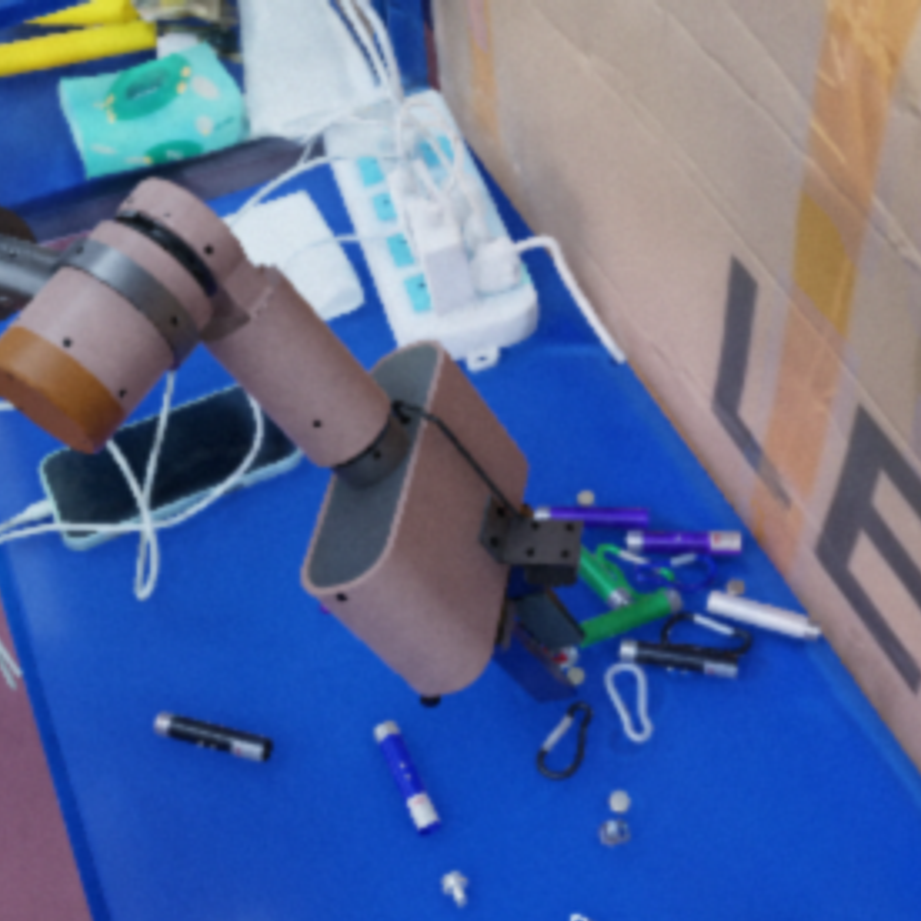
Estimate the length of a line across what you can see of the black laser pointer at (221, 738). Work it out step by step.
True span ≈ 6.2 cm
Endpoints: (156, 722), (270, 750)
Span in the image = √((270 - 156)² + (750 - 722)²) = 117 px
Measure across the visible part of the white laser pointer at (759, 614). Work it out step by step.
True span ≈ 5.9 cm
Endpoints: (711, 600), (820, 632)
Span in the image = √((820 - 711)² + (632 - 600)²) = 114 px
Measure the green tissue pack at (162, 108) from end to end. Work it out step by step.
True span ≈ 12.3 cm
Endpoints: (73, 132), (236, 89)
Span in the image = √((236 - 73)² + (132 - 89)²) = 169 px
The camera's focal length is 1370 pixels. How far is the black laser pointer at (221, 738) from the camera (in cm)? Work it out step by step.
Depth = focal length · true span / span in the image = 1370 · 6.2 / 117 = 72.6 cm
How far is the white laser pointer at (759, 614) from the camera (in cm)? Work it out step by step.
Depth = focal length · true span / span in the image = 1370 · 5.9 / 114 = 70.9 cm
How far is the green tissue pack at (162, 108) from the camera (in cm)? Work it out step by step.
Depth = focal length · true span / span in the image = 1370 · 12.3 / 169 = 99.7 cm
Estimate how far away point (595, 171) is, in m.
0.819
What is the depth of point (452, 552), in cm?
59.3
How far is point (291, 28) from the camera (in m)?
1.043
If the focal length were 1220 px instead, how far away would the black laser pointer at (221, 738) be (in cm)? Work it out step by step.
Depth = focal length · true span / span in the image = 1220 · 6.2 / 117 = 64.6 cm
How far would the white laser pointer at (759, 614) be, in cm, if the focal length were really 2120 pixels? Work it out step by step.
Depth = focal length · true span / span in the image = 2120 · 5.9 / 114 = 109.7 cm
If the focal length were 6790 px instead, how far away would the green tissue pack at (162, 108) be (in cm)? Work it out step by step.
Depth = focal length · true span / span in the image = 6790 · 12.3 / 169 = 494.2 cm
